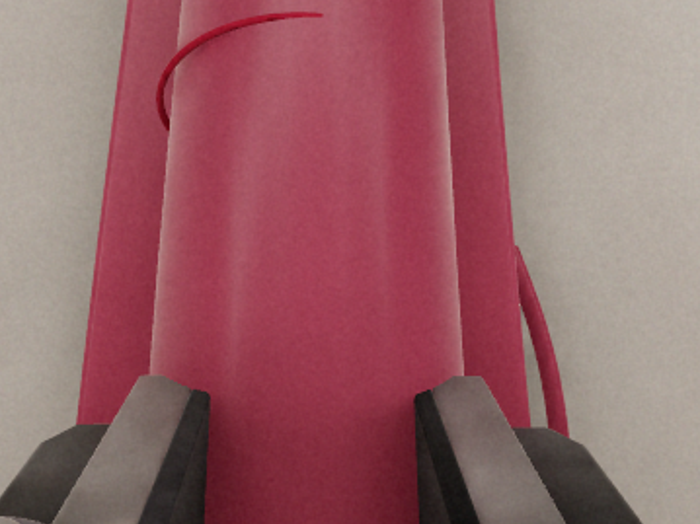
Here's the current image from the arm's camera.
Need depth of the surface at (402,98) from the camera. (Unit: inches) Reply in plain English.
Looks like 4.1 inches.
Need depth of the surface at (287,145) from the camera. (Unit: inches) Reply in plain English.
Looks like 3.8 inches.
Need depth of the surface at (474,312) from the camera. (Unit: inches) Reply in plain English.
Looks like 4.6 inches.
Need depth of the surface at (603,256) from the camera. (Unit: inches) Reply in plain English.
Looks like 5.8 inches.
Need depth of the surface at (439,441) from the camera. (Unit: inches) Reply in plain English.
Looks like 3.1 inches.
